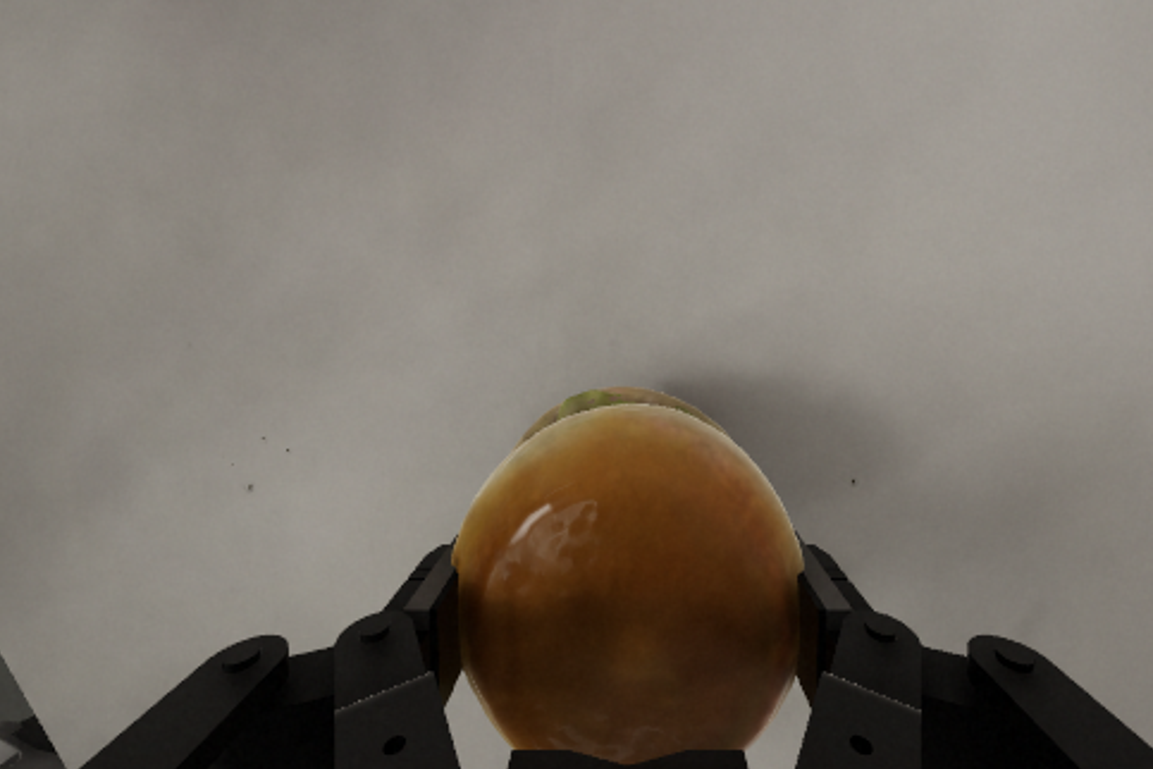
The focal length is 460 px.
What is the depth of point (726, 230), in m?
0.189
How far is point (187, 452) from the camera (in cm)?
19.5
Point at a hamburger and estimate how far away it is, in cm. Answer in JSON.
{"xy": [664, 638], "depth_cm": 9.0}
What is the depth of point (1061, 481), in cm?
19.6
